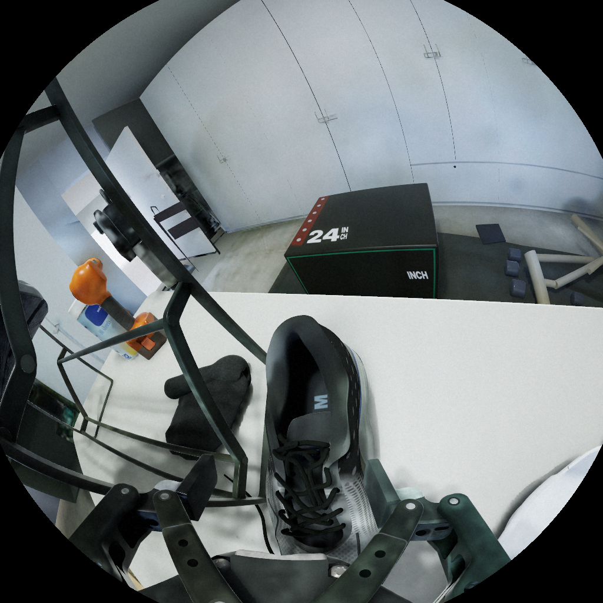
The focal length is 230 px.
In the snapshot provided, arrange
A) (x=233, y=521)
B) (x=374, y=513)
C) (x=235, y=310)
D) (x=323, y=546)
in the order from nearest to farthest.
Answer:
(x=374, y=513)
(x=323, y=546)
(x=233, y=521)
(x=235, y=310)

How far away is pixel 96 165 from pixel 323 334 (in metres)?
0.223

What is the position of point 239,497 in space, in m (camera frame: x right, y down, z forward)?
(-0.058, 0.182, 0.153)

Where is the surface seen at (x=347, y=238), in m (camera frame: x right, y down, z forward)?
(0.217, -0.294, 1.037)

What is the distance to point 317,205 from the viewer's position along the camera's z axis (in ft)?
4.644

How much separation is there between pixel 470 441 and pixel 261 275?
200.3cm

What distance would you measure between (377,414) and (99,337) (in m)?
0.598

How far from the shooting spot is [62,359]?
280 mm

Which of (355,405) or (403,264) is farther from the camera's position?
(403,264)

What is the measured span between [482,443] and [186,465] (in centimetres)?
35.9

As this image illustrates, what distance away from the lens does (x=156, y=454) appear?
0.861ft

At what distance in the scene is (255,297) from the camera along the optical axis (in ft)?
1.366

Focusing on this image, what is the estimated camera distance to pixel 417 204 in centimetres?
100.6

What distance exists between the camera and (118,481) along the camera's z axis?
9.40 inches

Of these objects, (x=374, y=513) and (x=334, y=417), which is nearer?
(x=374, y=513)

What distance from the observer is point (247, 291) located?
6.458 feet

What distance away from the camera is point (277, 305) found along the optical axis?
37.8 cm
